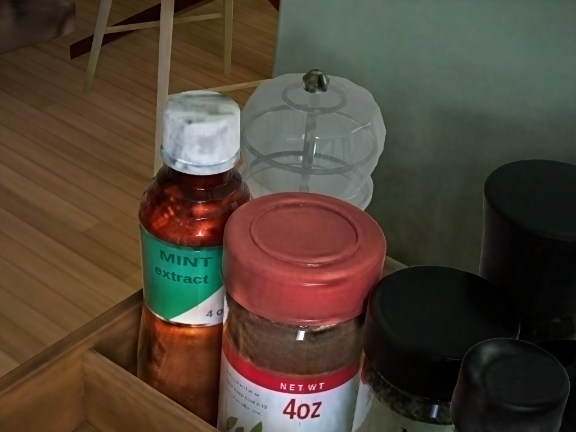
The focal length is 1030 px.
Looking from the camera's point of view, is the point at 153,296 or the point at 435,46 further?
the point at 435,46

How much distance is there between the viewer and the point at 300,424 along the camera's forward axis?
36.0 cm

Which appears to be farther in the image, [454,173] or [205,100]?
[454,173]

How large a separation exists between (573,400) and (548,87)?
13.7 centimetres

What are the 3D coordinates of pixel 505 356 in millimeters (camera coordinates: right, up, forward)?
(53, -34, 252)

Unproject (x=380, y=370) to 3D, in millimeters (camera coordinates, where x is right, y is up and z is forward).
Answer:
(29, -49, 326)

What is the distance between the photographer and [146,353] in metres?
0.403

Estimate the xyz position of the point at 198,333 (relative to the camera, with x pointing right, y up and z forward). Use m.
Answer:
(-0.034, -0.044, 0.389)

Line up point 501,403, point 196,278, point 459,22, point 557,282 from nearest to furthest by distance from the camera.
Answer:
point 501,403, point 557,282, point 196,278, point 459,22

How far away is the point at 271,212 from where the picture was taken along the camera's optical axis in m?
0.356

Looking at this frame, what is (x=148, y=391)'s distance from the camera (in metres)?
0.391

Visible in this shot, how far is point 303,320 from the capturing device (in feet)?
1.089

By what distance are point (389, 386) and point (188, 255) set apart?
87mm

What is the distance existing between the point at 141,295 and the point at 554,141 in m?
0.178

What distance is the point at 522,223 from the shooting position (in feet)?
1.099

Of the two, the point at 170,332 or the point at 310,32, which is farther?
the point at 310,32

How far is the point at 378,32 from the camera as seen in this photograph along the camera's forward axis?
0.438 meters

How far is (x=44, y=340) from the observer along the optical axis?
1.854 m

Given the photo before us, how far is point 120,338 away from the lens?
16.66 inches

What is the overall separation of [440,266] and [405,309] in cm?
2.8

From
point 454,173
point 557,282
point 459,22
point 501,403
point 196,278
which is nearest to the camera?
point 501,403

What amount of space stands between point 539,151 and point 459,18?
62 millimetres

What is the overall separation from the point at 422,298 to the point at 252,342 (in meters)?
0.059
